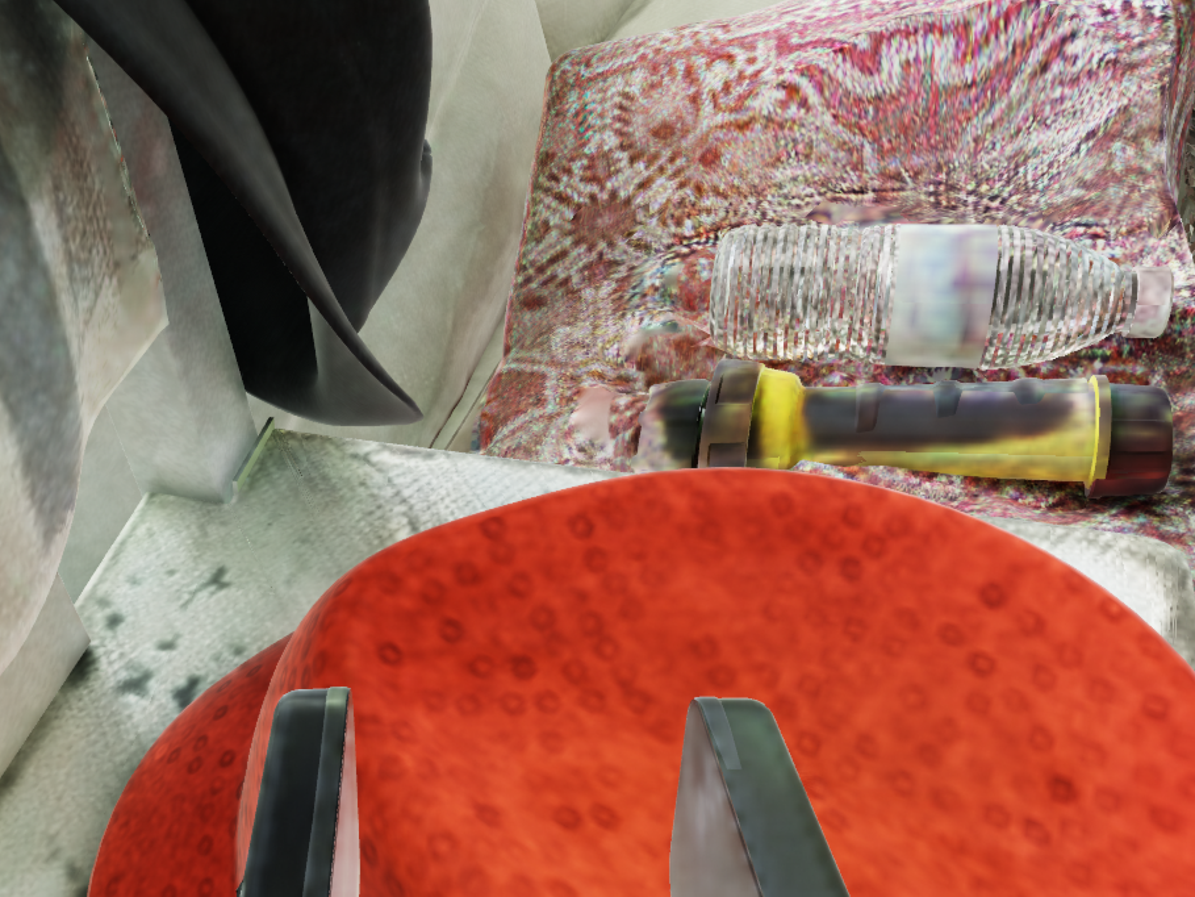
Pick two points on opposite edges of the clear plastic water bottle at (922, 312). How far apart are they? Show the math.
Real span ≈ 6.5 cm
Opposite edges: (922, 366), (924, 225)
Apparent span = sqrt((924 - 922)^2 + (366 - 225)^2) = 141 px
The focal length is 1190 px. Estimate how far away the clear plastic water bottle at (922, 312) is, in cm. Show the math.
Depth = focal length * real span / apparent span = 1190 * 6.5 / 141 = 54.9 cm
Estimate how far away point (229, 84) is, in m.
0.225
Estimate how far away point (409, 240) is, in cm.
32.1
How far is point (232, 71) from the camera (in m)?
0.231
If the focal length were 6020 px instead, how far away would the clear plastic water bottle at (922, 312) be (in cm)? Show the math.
Depth = focal length * real span / apparent span = 6020 * 6.5 / 141 = 277.5 cm
